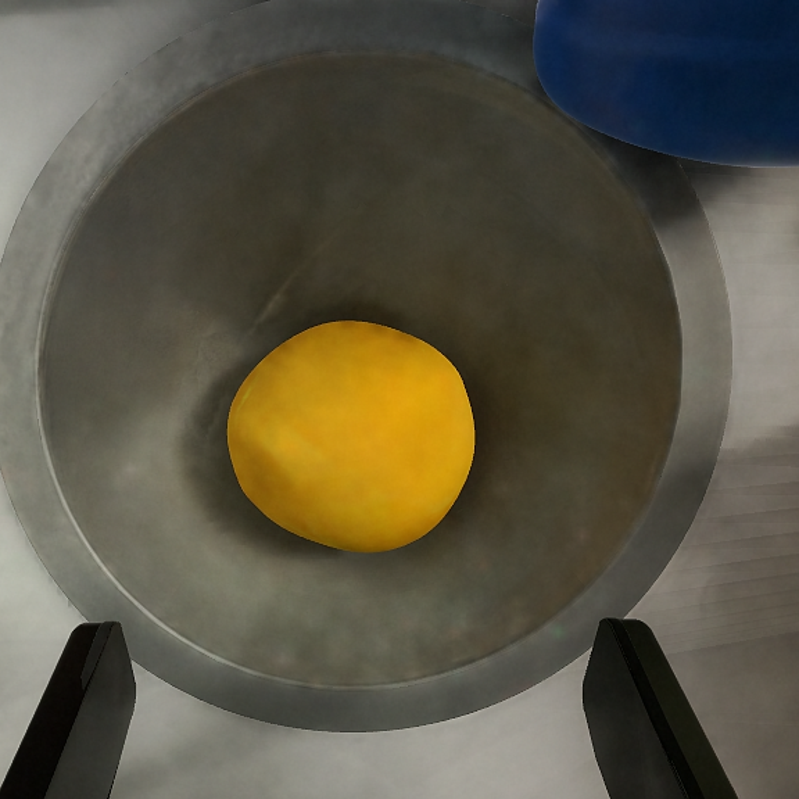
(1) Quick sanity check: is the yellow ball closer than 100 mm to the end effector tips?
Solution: Yes
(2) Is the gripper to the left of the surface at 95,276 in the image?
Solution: No
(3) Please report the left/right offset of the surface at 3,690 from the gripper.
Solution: 85 mm to the left
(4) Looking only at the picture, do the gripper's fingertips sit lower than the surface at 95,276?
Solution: Yes
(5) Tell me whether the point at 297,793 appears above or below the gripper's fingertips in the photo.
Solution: Below
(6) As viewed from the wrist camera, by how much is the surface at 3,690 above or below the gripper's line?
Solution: 48 mm down
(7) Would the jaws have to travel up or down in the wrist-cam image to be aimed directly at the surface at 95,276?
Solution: Up
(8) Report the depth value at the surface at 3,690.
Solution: Around 152 mm
